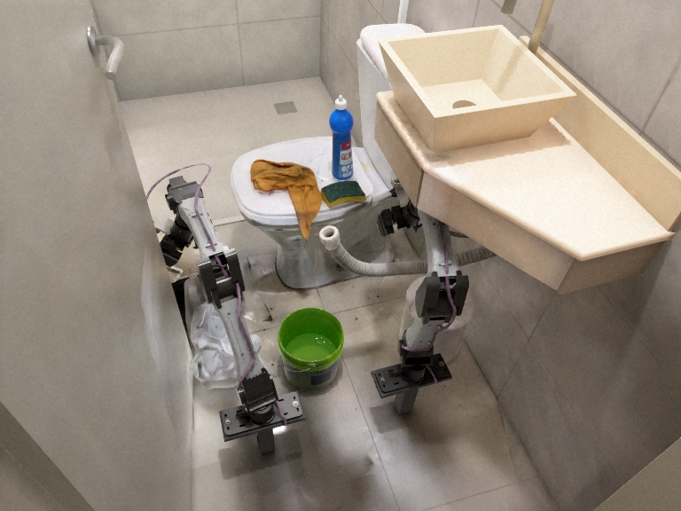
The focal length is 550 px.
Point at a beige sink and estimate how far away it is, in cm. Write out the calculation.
Location: (550, 145)
Edges: (432, 32), (614, 280)
Span in pixels = sqrt((614 - 432)^2 + (280 - 32)^2) = 308 px
Physical span: about 61.1 cm
Depth = focal length * physical span / span in pixels = 550 * 61.1 / 308 = 109.1 cm
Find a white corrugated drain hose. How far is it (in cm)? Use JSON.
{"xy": [406, 268], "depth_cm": 146.4}
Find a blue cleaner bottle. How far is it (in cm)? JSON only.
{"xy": [340, 117], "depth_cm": 152.6}
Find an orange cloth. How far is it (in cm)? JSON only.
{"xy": [298, 180], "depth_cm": 164.0}
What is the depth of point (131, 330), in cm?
100.1
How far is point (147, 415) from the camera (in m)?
1.059
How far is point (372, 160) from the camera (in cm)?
178.2
